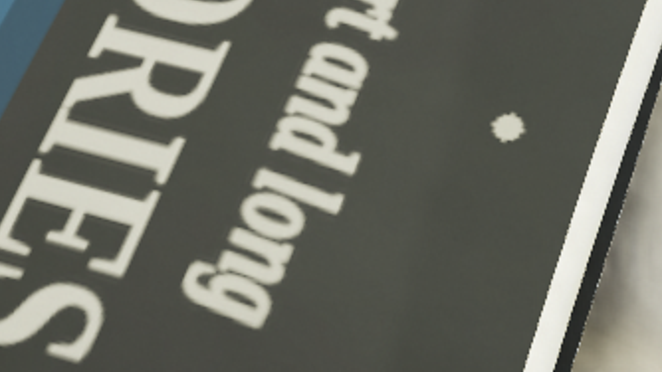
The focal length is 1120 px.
[request] Estimate depth: the surface at (x=102, y=359). Round it.
[reply] The surface at (x=102, y=359) sits about 15 cm away.
[request] i need the depth for the surface at (x=585, y=28)
Round it.
[reply] Its depth is about 16 cm.
[request] Tell me how far into the scene the surface at (x=452, y=355) sits, measured from the camera. Round it.
[reply] Approximately 14 cm.
[request] Where along the depth axis is the surface at (x=456, y=147), counting from the camera? Round it.
[reply] Somewhere near 15 cm.
[request] Let me know whether the surface at (x=595, y=188) is farther from the camera than 30 cm.
[reply] No.
